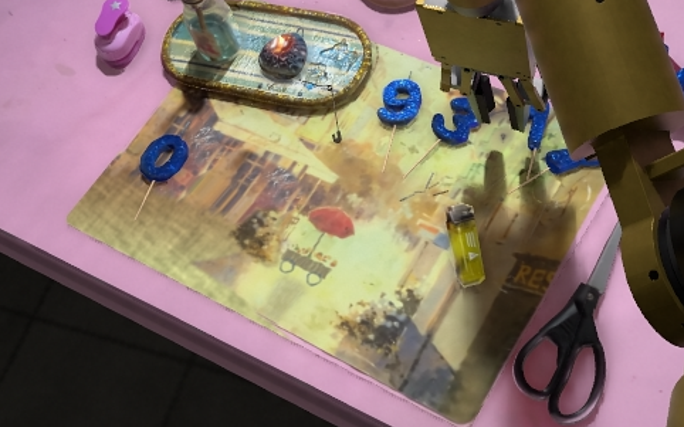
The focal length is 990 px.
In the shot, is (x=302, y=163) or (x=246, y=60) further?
(x=246, y=60)

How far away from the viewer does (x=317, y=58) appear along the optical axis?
3.440 ft

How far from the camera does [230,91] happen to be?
1.046 m

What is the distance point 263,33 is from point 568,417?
52.7cm

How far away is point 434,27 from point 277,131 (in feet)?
1.067

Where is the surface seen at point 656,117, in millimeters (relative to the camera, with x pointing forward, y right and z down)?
(487, 157, -48)

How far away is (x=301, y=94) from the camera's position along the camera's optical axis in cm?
103.0

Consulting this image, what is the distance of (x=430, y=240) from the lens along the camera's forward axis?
0.931 m

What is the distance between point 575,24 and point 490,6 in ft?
0.634

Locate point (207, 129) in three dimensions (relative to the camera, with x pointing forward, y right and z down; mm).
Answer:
(1043, -141, -88)

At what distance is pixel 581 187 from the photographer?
924 mm

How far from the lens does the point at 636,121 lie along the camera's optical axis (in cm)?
48.4

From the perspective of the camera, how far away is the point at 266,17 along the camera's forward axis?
1090mm

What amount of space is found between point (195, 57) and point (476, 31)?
449 millimetres

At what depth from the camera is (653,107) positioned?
0.483 meters

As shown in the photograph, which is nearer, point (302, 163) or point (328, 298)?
point (328, 298)

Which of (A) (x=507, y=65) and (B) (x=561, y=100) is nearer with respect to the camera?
(B) (x=561, y=100)

